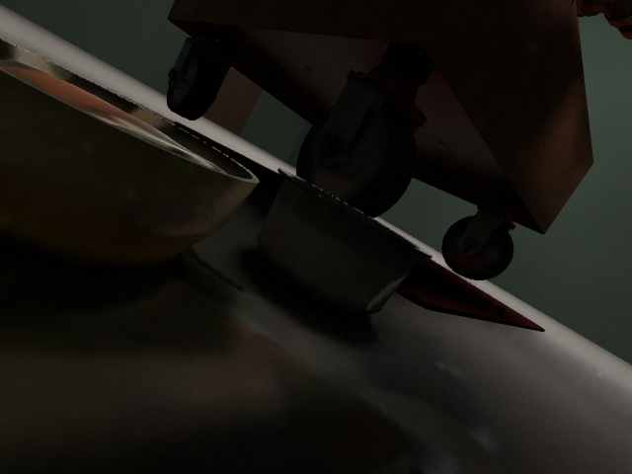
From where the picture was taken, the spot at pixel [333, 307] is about 15.6 cm away.
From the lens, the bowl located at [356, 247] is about 14.4 cm away.
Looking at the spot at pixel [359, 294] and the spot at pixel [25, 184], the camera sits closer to the spot at pixel [25, 184].
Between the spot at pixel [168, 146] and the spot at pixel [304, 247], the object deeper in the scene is the spot at pixel [304, 247].
